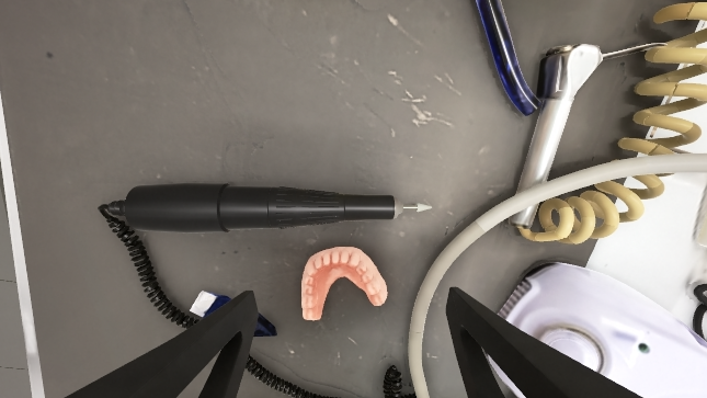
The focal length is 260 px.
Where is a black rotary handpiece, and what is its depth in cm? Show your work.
Location: (201, 209)
Endpoints: (107, 208), (429, 208)
Span in pixels = 429 − 107 = 322 px
True span ≈ 18.9 cm
Distance = focal length × true span / span in pixels = 260 × 18.9 / 322 = 15.3 cm
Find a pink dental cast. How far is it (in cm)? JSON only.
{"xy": [318, 263], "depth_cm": 16.4}
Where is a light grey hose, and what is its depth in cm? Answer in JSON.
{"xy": [605, 171], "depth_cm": 14.8}
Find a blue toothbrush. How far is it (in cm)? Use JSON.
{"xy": [505, 63], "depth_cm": 14.9}
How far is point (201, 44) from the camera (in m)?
0.145
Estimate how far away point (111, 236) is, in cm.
17.0
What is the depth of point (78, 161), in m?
0.156
